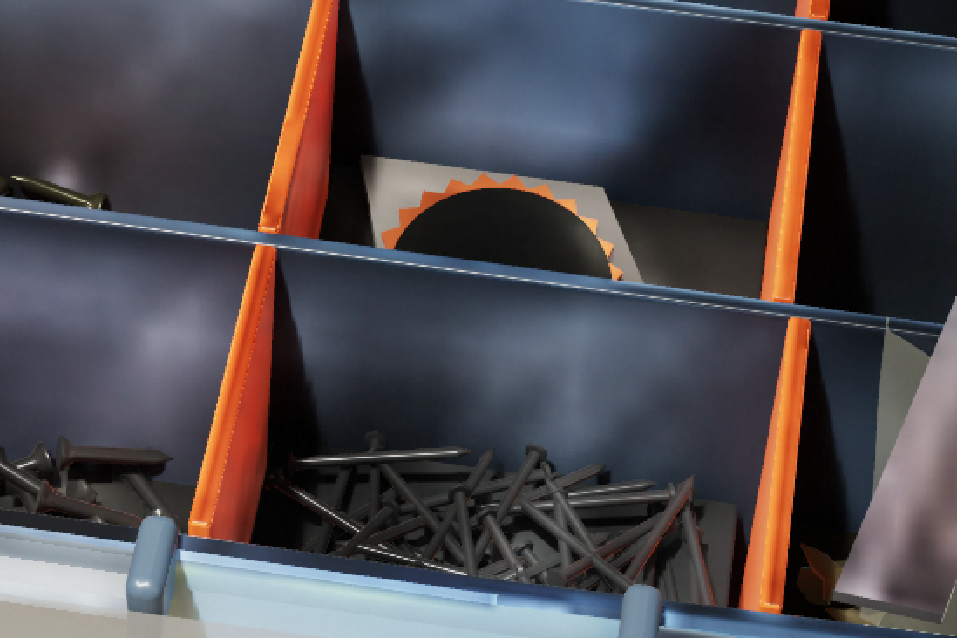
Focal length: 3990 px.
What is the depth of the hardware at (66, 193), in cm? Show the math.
Real size ≈ 1.1 cm
Edges: (19, 183), (102, 202)
Size in the image = √((102 - 19)² + (202 - 183)²) = 85 px
Depth = focal length · real size / size in the image = 3990 · 1.1 / 85 = 51.6 cm
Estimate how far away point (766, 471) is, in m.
0.443
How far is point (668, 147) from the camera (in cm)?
48.9
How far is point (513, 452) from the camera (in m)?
0.461
